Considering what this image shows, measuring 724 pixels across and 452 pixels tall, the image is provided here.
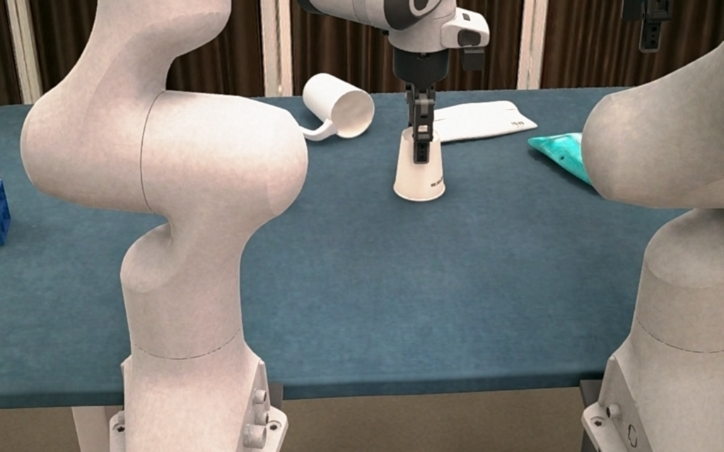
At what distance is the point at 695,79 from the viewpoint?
33.23 inches

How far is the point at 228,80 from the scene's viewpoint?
7.157ft

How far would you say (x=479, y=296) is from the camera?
4.320 ft

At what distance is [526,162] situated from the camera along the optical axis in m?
1.594

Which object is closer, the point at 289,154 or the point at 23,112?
the point at 289,154

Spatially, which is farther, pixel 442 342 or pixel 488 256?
pixel 488 256

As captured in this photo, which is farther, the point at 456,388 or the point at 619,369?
the point at 456,388

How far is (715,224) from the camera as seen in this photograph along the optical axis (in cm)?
98.1

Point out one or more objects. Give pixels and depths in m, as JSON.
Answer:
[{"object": "white cup", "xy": [350, 112], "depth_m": 1.705}]

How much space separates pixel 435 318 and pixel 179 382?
0.378 meters

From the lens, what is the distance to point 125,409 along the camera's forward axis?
1036 millimetres

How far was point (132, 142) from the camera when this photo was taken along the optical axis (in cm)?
88.7

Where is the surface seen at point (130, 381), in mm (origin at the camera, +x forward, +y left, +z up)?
(1043, 228, -154)

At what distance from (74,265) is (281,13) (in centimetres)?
87.6

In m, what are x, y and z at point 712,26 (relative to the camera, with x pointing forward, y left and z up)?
(2.053, -0.680, 0.388)

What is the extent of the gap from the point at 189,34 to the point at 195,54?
4.315ft

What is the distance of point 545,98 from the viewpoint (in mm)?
1773

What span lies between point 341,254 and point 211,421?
433 mm
